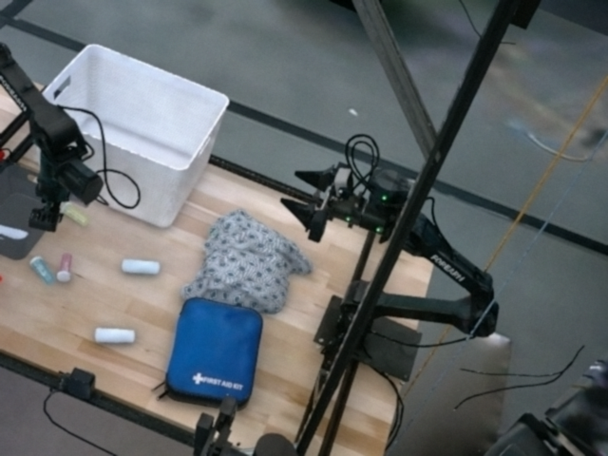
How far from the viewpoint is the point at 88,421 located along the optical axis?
7.968ft

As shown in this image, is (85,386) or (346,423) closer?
(85,386)

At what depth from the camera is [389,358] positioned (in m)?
1.785

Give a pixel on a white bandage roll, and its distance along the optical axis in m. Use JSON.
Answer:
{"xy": [131, 268], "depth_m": 1.779}

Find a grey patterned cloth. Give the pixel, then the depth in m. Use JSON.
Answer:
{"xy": [264, 269], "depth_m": 1.805}

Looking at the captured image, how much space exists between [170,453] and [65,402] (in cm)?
35.5

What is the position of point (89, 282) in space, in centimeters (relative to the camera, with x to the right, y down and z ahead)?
(-46.1, 11.8, 175.1)

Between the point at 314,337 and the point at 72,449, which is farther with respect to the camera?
the point at 72,449

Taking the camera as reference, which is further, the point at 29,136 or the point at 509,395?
the point at 509,395

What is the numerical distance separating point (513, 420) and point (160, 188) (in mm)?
1641

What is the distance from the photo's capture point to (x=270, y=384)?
169.3 centimetres

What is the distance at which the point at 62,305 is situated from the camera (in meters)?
1.695

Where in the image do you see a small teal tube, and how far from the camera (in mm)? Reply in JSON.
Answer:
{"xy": [49, 277], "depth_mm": 1706}

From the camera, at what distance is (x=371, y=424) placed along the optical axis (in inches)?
66.51

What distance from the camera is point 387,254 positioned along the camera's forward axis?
1.083 m

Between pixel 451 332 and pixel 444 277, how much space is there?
264 millimetres

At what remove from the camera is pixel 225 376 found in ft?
5.291

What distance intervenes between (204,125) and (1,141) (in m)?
0.482

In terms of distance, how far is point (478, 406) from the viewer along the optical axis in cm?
281.9

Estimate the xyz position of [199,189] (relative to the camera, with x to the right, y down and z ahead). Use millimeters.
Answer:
(-258, -95, 2017)
